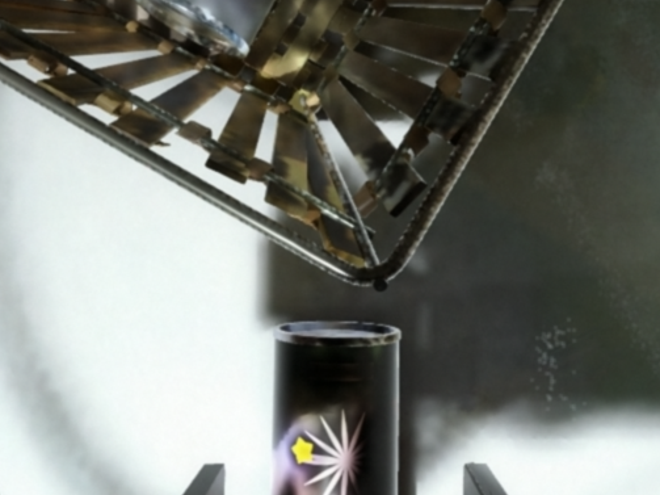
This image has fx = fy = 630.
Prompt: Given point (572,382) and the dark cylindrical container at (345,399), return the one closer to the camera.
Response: the dark cylindrical container at (345,399)

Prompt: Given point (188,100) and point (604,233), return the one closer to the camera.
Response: point (188,100)

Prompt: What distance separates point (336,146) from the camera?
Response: 23.6 centimetres

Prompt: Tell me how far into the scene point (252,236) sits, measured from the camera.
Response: 23.7 centimetres

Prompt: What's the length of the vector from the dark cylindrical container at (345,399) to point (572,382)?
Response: 9.2 centimetres

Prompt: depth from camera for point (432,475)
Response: 23.3 centimetres

